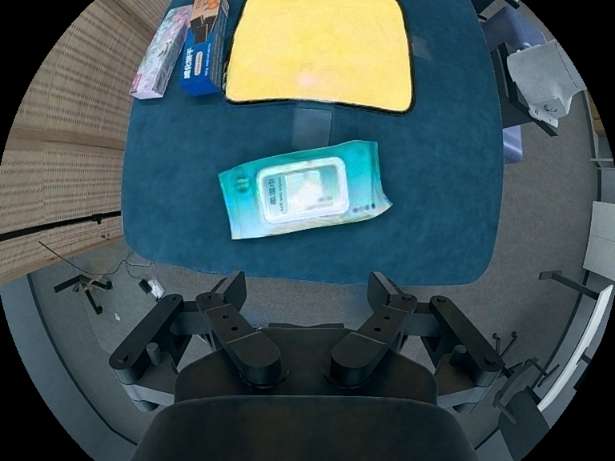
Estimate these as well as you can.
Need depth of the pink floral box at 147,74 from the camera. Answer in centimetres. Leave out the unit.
21.9

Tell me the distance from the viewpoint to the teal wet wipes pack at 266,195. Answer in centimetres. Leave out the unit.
24.3

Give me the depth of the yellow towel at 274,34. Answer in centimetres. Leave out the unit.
24.1

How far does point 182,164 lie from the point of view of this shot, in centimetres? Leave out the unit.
28.2

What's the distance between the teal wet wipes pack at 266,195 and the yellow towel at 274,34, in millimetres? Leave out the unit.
272

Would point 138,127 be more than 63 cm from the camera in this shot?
no

